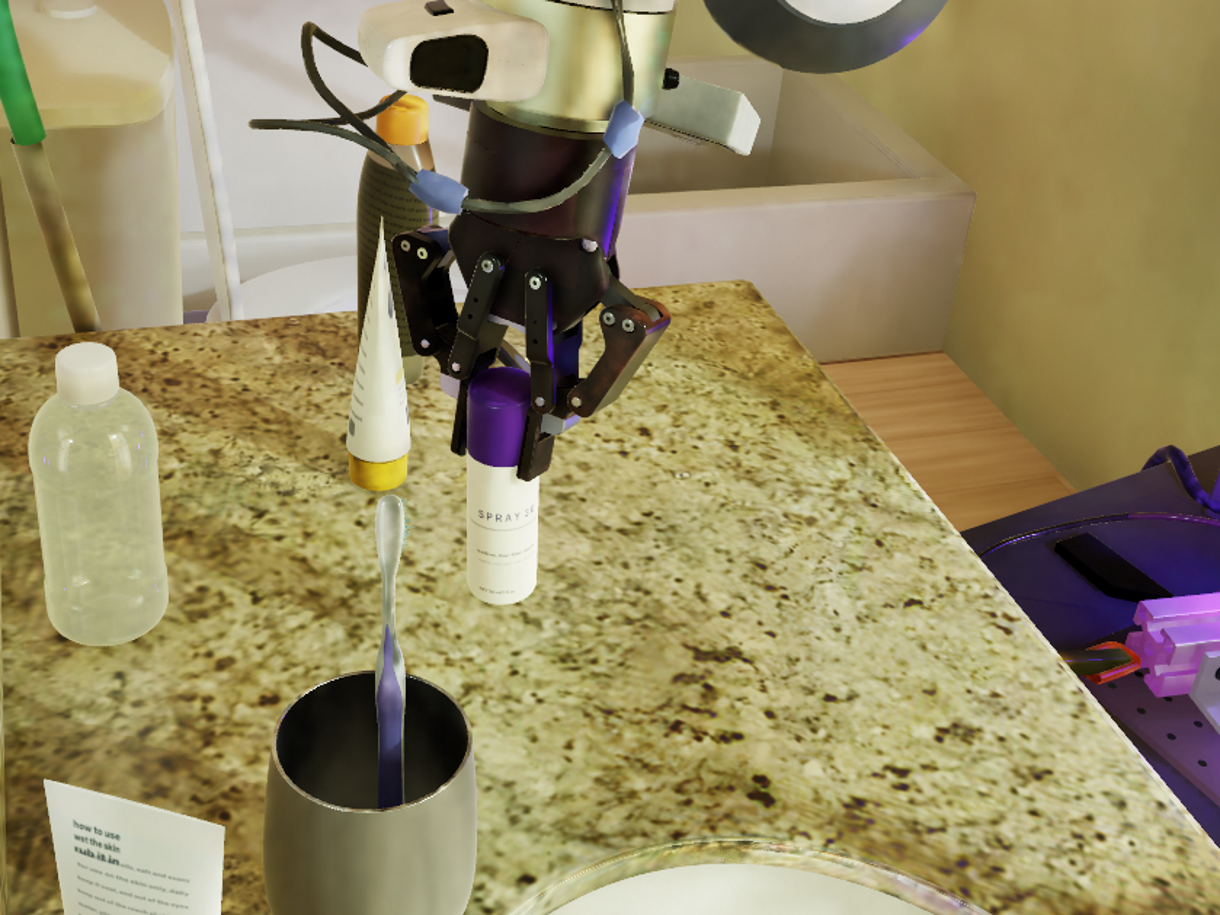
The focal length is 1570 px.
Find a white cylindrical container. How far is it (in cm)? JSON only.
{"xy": [498, 549], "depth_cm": 76.3}
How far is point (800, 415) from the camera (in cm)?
106.8
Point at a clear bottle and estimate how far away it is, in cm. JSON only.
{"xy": [111, 556], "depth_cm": 77.2}
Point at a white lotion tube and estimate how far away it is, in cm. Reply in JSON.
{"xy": [383, 413], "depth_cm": 91.0}
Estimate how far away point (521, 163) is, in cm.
66.4
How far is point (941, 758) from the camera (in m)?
0.799
